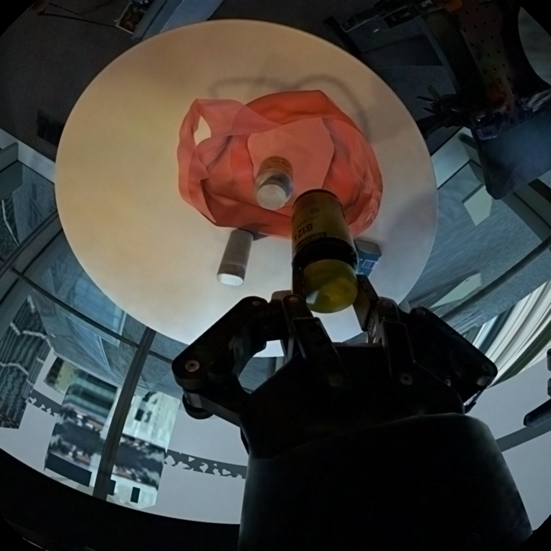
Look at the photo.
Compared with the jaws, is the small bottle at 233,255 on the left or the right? Left, judging by the image.
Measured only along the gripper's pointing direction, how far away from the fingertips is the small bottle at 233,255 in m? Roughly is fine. I'd say 0.23 m.
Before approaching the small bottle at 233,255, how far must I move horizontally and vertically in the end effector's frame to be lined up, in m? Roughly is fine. Go 0.12 m to the left and 0.07 m down.
